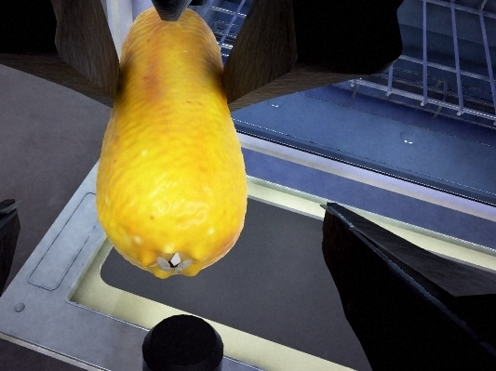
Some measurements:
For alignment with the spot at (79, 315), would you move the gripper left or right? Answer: Left for the spot at (79, 315).
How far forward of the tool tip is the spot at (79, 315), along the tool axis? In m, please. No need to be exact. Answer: Around 0.04 m to go.
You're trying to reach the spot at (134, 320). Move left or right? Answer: Should be left.
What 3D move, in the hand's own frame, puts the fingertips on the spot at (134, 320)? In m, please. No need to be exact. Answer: Move the gripper 0.02 m left, 0.08 m down and 0.04 m forward.
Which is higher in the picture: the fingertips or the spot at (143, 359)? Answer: In the picture, the fingertips appear higher than the spot at (143, 359).
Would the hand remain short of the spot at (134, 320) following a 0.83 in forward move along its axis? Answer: yes
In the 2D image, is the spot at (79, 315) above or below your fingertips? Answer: The spot at (79, 315) appears below the fingertips in the 2D image.
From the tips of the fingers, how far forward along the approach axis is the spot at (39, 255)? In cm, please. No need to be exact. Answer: Approx. 7 cm.
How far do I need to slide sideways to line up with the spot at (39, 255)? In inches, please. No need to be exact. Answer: From here, 3 in left.
